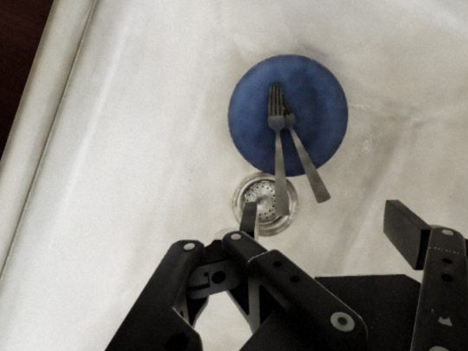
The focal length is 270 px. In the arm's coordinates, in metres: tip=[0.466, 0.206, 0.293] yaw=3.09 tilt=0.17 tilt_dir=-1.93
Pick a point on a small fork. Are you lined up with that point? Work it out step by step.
Small fork: pixel (307, 164)
Where the gripper would land: (281, 169)
Gap right in the image ~ 0.038 m
Gap up in the image ~ 0.007 m
Image right, in the arm's axes = (cos(yaw), sin(yaw)) = (cos(3.09), sin(3.09)) = (-0.999, 0.052)
Image up, in the arm's axes = (-sin(yaw), cos(yaw)) = (-0.052, -0.999)
Move = gap right * image right + gap up * image up = 0.038 * (-0.999, 0.052) + 0.007 * (-0.052, -0.999) = (-0.038, -0.005) m
Target = tip + move = (0.466, 0.206) + (-0.038, -0.005) = (0.428, 0.201) m
Distance to move = sqrt((-0.038)**2 + (-0.005)**2) = 0.038 m
Lined up (within 0.02 m)? 0.038 >= 0.02, so no
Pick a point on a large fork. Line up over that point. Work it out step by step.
Large fork: pixel (275, 121)
Where the gripper would land: (281, 169)
Gap right in the image ~ -0.006 m
Gap up in the image ~ 0.072 m
Image right, in the arm's axes = (cos(yaw), sin(yaw)) = (cos(3.09), sin(3.09)) = (-0.999, 0.052)
Image up, in the arm's axes = (-sin(yaw), cos(yaw)) = (-0.052, -0.999)
Move = gap right * image right + gap up * image up = -0.006 * (-0.999, 0.052) + 0.072 * (-0.052, -0.999) = (0.002, -0.072) m
Target = tip + move = (0.466, 0.206) + (0.002, -0.072) = (0.468, 0.134) m
Distance to move = sqrt(0.002**2 + (-0.072)**2) = 0.072 m
Lined up before the move (within 0.02 m)? 0.072 >= 0.02, so no
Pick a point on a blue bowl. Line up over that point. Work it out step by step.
Blue bowl: pixel (296, 74)
Where the gripper would land: (281, 169)
Gap right in the image ~ 0.027 m
Gap up in the image ~ 0.142 m
Image right, in the arm's axes = (cos(yaw), sin(yaw)) = (cos(3.09), sin(3.09)) = (-0.999, 0.052)
Image up, in the arm's axes = (-sin(yaw), cos(yaw)) = (-0.052, -0.999)
Move = gap right * image right + gap up * image up = 0.027 * (-0.999, 0.052) + 0.142 * (-0.052, -0.999) = (-0.034, -0.140) m
Target = tip + move = (0.466, 0.206) + (-0.034, -0.140) = (0.432, 0.066) m
Distance to move = sqrt((-0.034)**2 + (-0.140)**2) = 0.144 m
Lined up before the move (within 0.02 m)? 0.144 >= 0.02, so no
